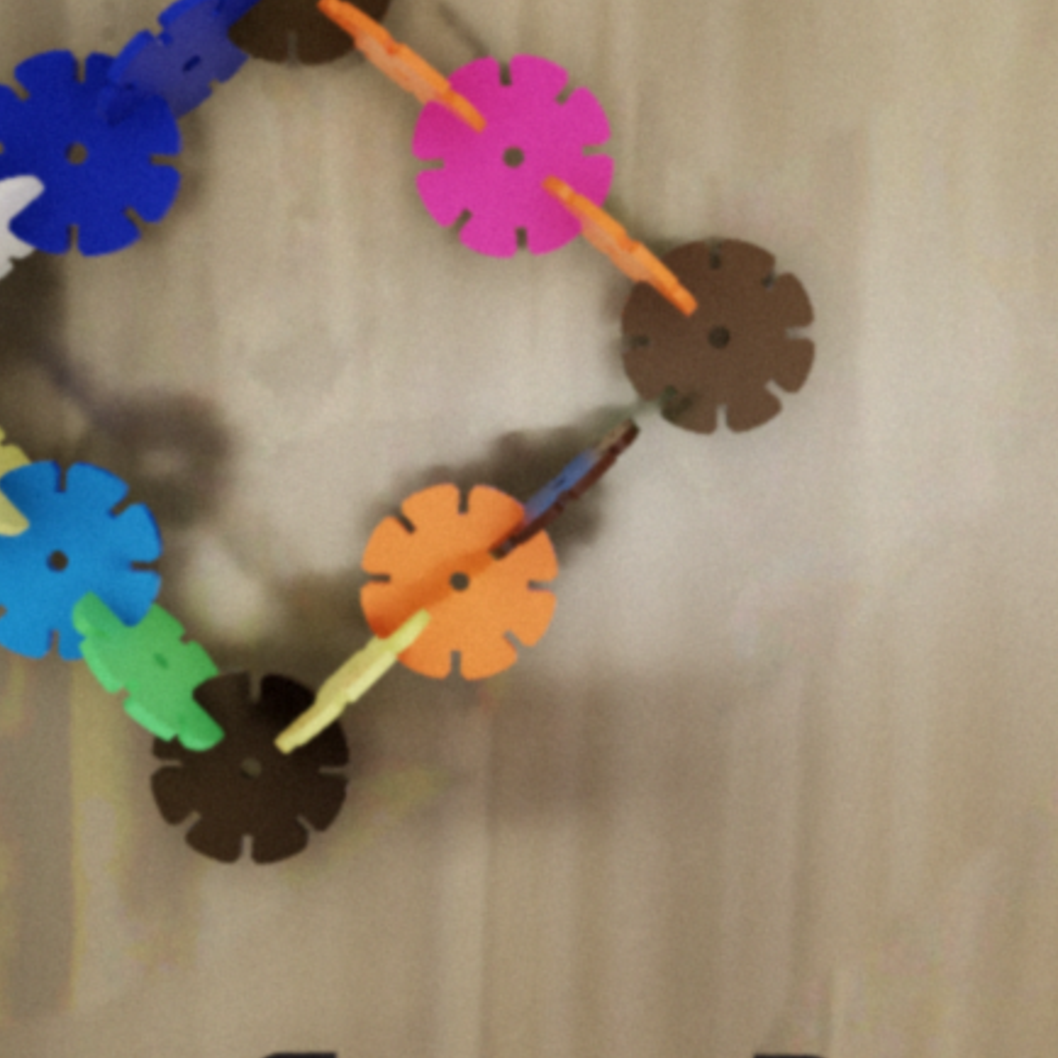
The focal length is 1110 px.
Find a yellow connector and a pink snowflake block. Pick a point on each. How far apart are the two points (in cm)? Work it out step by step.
Yellow connector: at (376, 661), depth ≈ 16.9 cm
Pink snowflake block: at (549, 123), depth ≈ 17.8 cm
Gap across the image ≈ 8.9 cm
Depth gap = 17.8 − 16.9 = 0.9 cm
Total distance = √(gap across the image² + depth gap²) = √(8.9² + 0.9²) = 8.9 cm
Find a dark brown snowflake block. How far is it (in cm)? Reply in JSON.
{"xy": [274, 795], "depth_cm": 18.2}
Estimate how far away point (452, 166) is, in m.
0.178
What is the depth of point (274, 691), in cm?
18.1
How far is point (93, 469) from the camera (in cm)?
17.8
